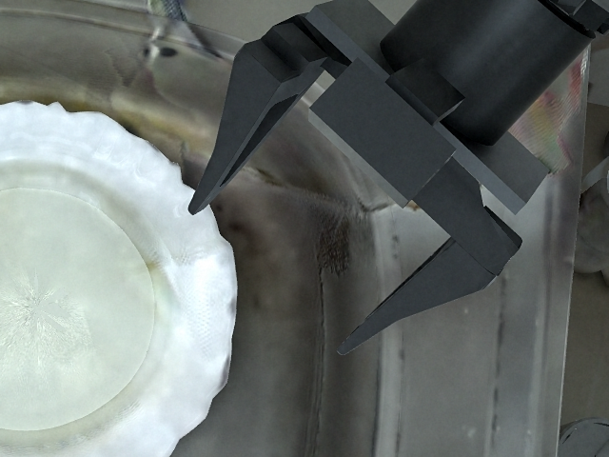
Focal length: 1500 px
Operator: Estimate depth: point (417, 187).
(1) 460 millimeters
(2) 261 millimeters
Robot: 1
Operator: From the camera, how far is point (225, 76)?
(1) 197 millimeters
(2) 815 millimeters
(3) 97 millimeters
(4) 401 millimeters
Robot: 2
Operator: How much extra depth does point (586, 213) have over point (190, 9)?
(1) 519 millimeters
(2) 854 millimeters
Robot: 2
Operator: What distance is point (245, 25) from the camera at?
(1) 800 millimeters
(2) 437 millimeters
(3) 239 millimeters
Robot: 1
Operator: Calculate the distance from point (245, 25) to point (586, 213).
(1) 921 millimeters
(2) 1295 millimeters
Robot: 1
